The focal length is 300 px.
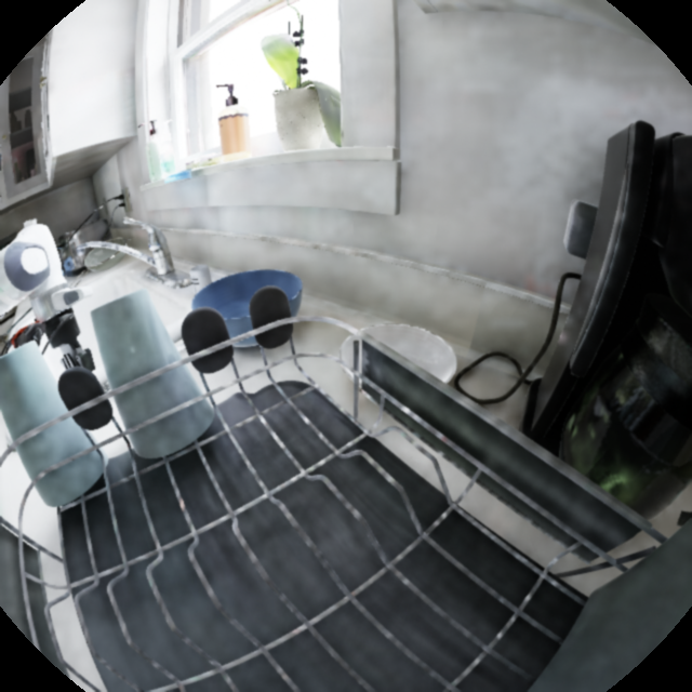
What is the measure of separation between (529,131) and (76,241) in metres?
1.396

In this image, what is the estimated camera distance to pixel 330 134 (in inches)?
14.23

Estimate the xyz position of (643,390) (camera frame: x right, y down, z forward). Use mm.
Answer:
(185, 28, 117)

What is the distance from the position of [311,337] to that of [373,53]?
42.0cm

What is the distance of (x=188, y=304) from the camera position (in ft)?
1.716

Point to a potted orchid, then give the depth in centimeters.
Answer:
(293, 122), 37.2 centimeters

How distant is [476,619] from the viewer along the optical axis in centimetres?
12.2

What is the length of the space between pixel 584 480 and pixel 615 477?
6.6cm

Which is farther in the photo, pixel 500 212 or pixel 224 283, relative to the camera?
pixel 224 283

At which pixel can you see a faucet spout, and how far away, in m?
(96,243), 0.530 m

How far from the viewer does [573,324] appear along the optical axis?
0.212 m

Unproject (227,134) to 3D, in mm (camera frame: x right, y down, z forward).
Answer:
(-240, -428, 465)

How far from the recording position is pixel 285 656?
0.354 ft

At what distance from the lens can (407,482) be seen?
8.31 inches

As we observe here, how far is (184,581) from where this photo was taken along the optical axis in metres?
0.143

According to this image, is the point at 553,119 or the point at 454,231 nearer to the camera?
the point at 553,119

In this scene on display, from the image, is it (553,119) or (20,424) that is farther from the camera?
(553,119)

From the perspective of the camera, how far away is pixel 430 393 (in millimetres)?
189

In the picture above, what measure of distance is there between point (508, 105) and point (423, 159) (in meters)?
0.135

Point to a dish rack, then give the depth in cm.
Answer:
(441, 412), 18.7 cm
